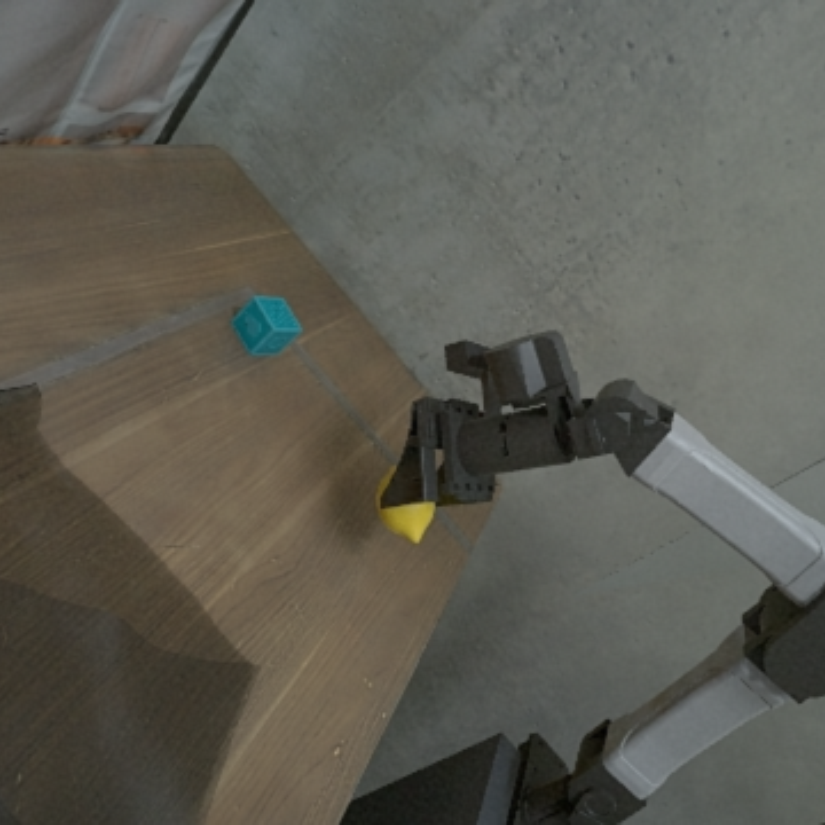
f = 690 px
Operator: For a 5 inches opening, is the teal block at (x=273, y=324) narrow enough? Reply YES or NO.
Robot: YES
